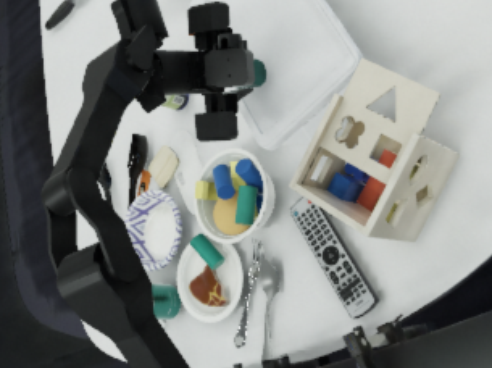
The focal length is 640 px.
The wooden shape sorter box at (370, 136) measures 19.6 centimetres across.
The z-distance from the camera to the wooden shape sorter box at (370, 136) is 81.6 centimetres.
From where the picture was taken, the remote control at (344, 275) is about 90.4 centimetres away.
